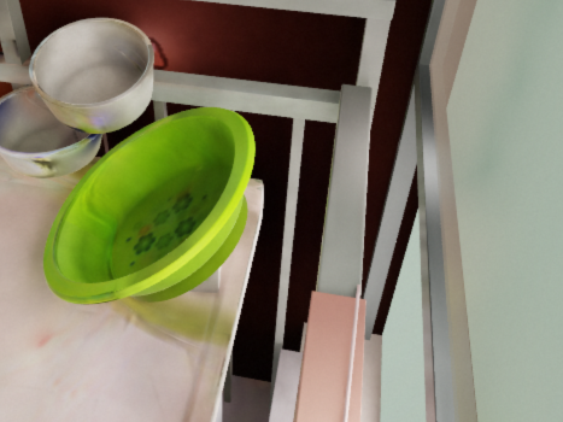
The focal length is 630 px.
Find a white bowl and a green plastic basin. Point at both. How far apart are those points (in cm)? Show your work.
White bowl: pixel (99, 62), depth: about 113.9 cm
Green plastic basin: pixel (136, 233), depth: about 100.4 cm
Offset across the image: about 30.6 cm
Depth offset = 113.9 - 100.4 = 13.5 cm
Total distance = sqrt(offset across the image^2 + depth offset^2) = sqrt(30.6^2 + 13.5^2) = 33.4 cm
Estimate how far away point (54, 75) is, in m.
1.096
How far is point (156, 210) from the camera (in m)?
1.020
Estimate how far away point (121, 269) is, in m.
0.958
